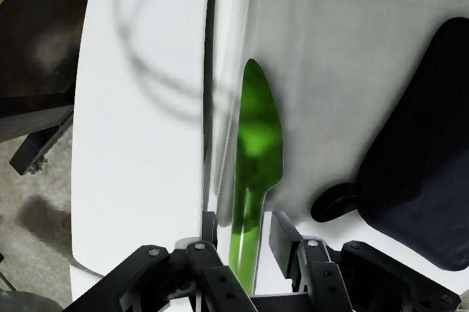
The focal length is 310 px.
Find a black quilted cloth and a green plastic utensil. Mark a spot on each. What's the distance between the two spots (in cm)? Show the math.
Black quilted cloth: at (452, 160), depth ≈ 15.9 cm
Green plastic utensil: at (265, 145), depth ≈ 15.4 cm
Difference in the image plane ≈ 13.8 cm
Depth difference = 15.9 - 15.4 = 0.5 cm
Straight-line distance = sqrt(difference in the image plane^2 + depth difference^2) = sqrt(13.8^2 + 0.5^2) = 13.8 cm
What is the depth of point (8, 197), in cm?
113.0
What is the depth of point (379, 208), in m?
0.166
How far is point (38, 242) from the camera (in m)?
1.181
